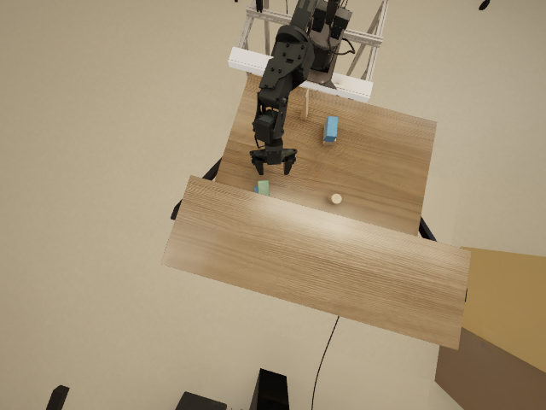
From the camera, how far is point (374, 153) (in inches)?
19.96

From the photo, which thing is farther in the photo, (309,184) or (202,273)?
(309,184)

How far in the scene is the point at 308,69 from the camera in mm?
240

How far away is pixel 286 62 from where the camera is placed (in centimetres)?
22.8

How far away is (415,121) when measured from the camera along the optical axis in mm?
519

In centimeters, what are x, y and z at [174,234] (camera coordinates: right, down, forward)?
(-21.2, 6.3, 34.7)

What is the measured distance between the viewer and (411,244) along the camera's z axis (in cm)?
34.5

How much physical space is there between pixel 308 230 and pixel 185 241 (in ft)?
0.867

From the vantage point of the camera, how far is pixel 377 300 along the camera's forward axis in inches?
13.10

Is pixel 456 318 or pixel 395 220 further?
pixel 395 220

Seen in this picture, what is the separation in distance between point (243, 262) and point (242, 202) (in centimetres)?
12.7

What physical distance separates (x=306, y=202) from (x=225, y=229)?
0.256 meters

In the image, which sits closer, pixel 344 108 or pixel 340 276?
pixel 340 276

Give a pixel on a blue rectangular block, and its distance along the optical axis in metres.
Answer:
[332, 137], 0.453 metres

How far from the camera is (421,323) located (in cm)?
32.8

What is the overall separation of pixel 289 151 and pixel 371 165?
313 mm

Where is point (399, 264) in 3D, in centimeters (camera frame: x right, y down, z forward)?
(26.7, 12.5, 34.1)

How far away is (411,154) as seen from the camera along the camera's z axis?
507mm
